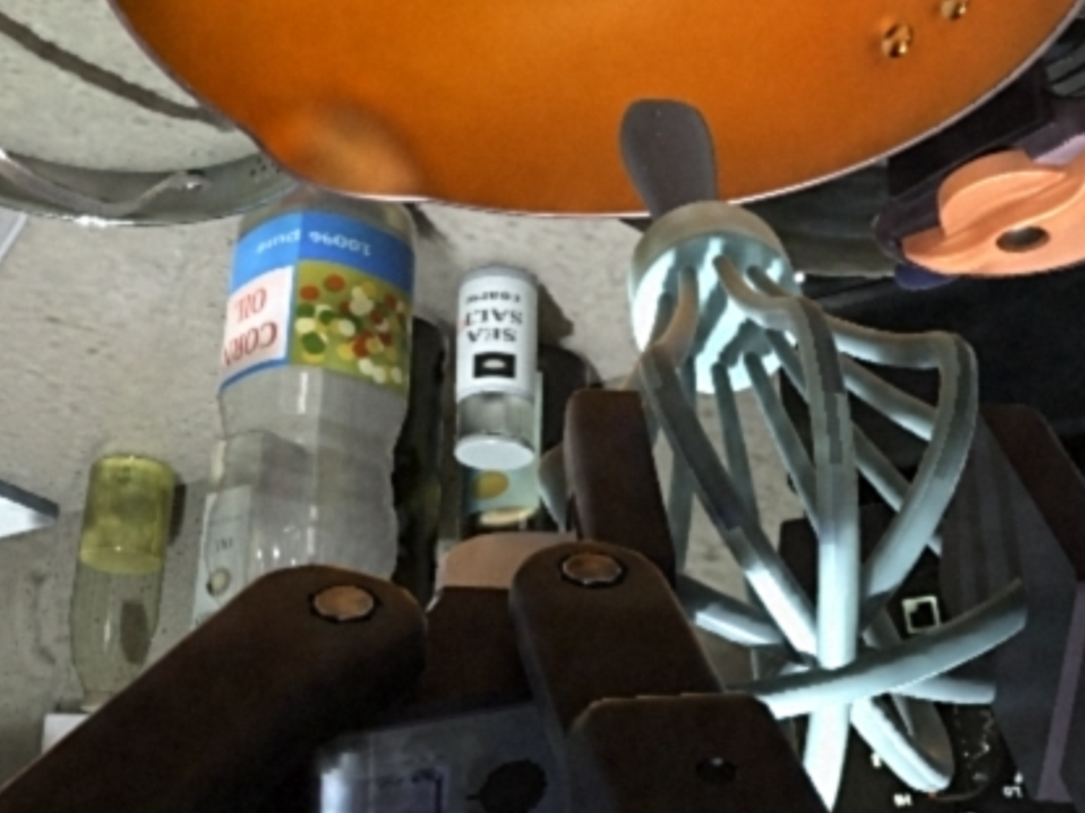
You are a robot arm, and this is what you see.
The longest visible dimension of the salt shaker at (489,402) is 109 mm.
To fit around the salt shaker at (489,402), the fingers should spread 43 mm.
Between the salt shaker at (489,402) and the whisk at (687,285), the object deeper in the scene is the salt shaker.
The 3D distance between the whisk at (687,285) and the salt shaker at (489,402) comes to 621 mm.
